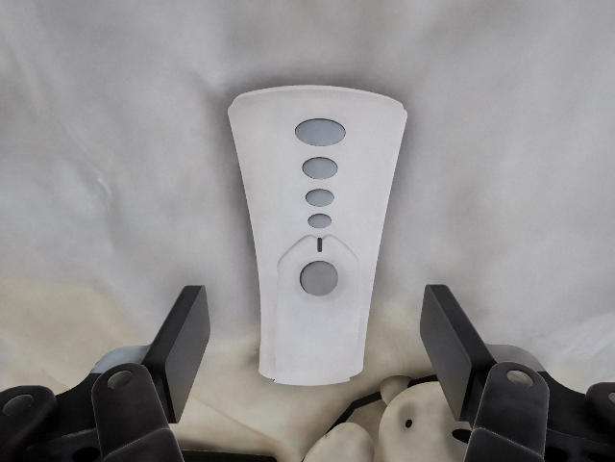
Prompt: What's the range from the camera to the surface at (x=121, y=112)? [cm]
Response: About 12.8 cm.

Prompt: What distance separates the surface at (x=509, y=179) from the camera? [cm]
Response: About 15.1 cm.

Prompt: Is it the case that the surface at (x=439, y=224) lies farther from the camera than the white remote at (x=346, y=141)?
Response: Yes.

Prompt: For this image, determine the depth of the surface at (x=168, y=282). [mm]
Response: About 151 mm.

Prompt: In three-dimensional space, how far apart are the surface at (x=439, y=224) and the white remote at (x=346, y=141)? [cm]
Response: About 6.8 cm.

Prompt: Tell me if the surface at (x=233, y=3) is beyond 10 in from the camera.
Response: No.

